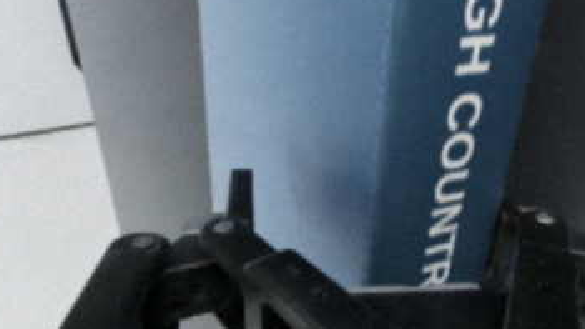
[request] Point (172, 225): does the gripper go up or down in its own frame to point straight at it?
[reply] Down
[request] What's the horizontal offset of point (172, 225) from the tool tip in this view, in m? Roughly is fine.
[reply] 0.14 meters to the left
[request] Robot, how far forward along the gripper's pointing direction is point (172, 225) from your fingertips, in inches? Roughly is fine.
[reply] 14 inches
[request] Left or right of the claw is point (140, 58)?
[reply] Left
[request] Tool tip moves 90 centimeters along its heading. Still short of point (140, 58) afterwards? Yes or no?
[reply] No
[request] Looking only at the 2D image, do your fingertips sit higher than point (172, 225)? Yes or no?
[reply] Yes
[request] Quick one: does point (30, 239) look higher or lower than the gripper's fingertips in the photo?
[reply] Lower
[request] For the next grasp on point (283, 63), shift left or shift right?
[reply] Left
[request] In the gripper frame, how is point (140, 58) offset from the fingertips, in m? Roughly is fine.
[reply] 0.16 meters to the left, then 0.02 meters down, then 0.38 meters forward
